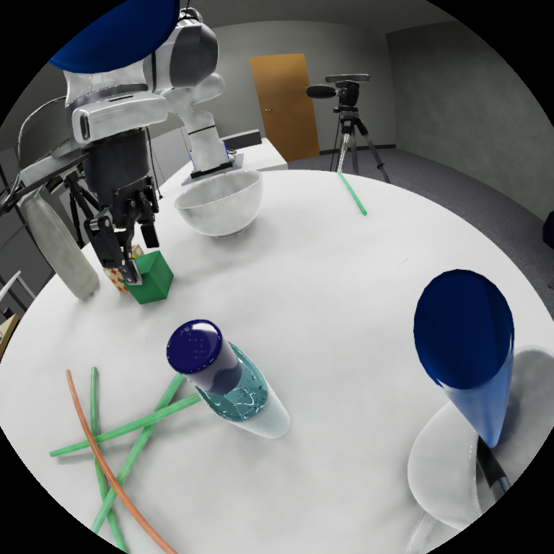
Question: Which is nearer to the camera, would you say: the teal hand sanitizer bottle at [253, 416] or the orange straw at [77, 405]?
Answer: The teal hand sanitizer bottle.

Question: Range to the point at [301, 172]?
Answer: About 22.1 inches.

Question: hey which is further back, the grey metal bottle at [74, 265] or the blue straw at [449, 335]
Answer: The grey metal bottle.

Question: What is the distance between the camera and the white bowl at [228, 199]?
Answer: About 10.7 inches.

